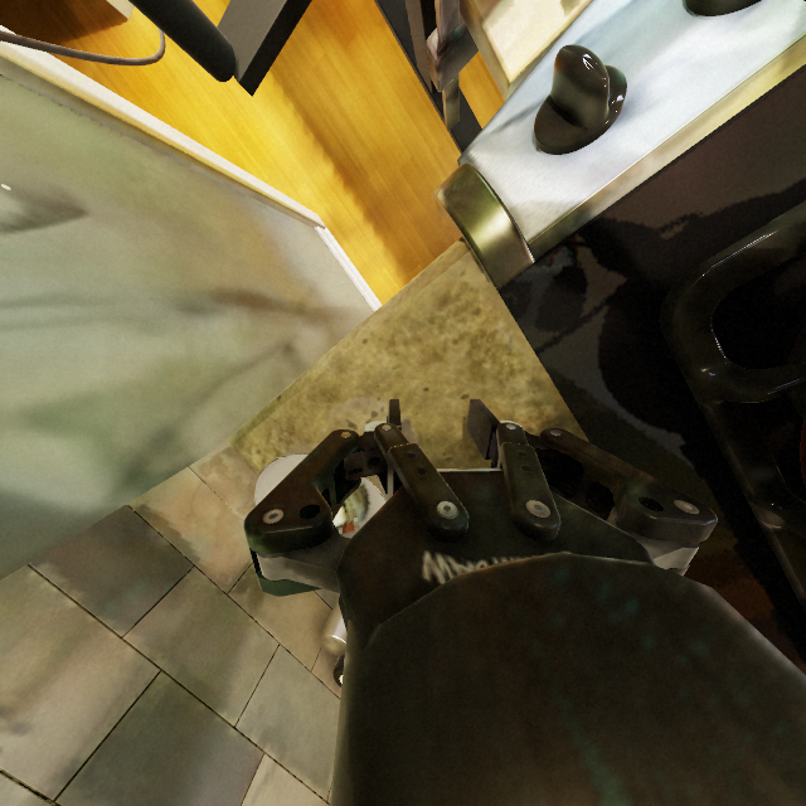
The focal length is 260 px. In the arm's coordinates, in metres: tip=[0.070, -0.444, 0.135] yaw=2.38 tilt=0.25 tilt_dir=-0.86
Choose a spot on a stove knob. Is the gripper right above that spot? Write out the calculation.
Stove knob: pixel (572, 95)
Spot straight below the gripper: (438, 389)
Offset right in the image ≈ 0.060 m
Offset up in the image ≈ 0.173 m
Image right, in the arm's axes = (cos(yaw), sin(yaw)) = (cos(2.38), sin(2.38)) = (-0.724, 0.690)
Image up, in the arm's axes = (-sin(yaw), cos(yaw)) = (-0.690, -0.724)
Move = offset right × image right + offset up × image up = 0.060 × (-0.724, 0.690) + 0.173 × (-0.690, -0.724) = (-0.163, -0.084) m
Target = tip + move = (0.070, -0.444) + (-0.163, -0.084) = (-0.093, -0.528) m
Distance to move = √((-0.163)² + (-0.084)²) = 0.183 m
Lined up (within 0.02 m)? 0.183 ≥ 0.02, so no
